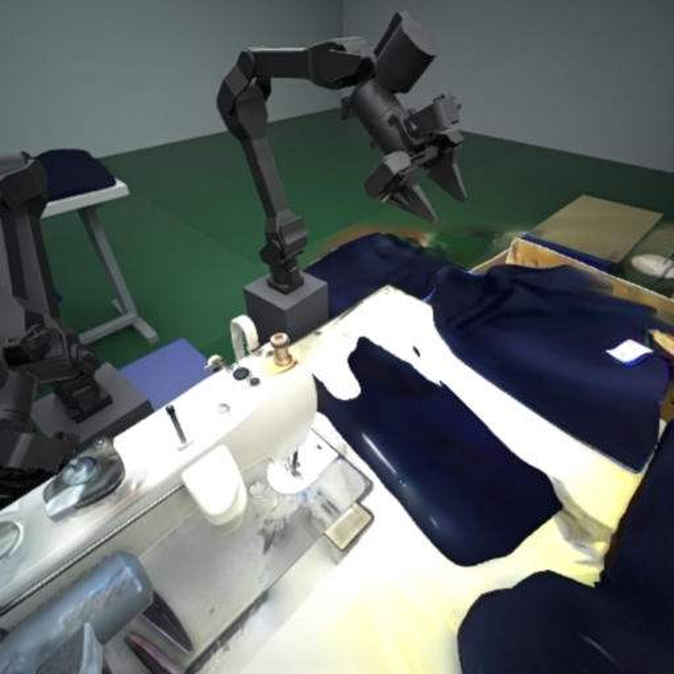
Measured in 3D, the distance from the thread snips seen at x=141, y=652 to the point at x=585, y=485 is 56.5 cm.
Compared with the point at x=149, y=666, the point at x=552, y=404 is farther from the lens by 24.8 cm.
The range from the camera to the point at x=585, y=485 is 53.6 cm.
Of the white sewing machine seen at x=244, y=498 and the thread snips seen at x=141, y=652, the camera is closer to the white sewing machine.
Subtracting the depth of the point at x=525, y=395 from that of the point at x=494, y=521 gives -15.9 cm.
